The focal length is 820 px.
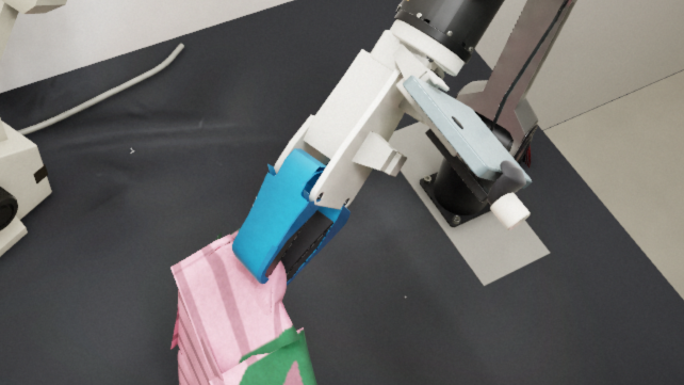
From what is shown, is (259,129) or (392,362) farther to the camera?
(259,129)

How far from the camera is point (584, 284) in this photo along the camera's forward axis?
1012mm

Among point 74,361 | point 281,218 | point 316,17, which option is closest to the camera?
point 281,218

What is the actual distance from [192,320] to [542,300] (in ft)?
1.743

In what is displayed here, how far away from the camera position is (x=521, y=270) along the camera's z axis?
1013mm

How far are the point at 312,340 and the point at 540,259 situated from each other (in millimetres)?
308

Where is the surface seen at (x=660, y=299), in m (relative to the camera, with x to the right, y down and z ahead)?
(0.390, 0.131, 1.011)

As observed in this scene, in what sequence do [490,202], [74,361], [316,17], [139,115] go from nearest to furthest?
[490,202] → [74,361] → [139,115] → [316,17]

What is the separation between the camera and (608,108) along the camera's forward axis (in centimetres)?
219.2

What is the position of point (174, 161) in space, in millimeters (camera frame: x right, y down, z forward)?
(-216, -40, 1050)

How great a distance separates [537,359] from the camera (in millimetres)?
947

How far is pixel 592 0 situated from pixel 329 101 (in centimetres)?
135.8

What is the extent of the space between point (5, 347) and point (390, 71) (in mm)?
590

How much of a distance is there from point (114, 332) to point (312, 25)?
550 millimetres

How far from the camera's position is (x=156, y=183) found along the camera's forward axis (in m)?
1.028

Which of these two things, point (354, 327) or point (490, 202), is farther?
point (354, 327)

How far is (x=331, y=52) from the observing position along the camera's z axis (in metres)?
1.189

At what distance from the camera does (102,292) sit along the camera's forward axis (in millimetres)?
935

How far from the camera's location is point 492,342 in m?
0.953

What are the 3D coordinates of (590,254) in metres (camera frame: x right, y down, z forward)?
(0.314, 0.078, 1.038)

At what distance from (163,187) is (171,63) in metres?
0.211

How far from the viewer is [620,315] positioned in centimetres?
99.2

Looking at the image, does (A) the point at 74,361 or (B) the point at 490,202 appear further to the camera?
(A) the point at 74,361
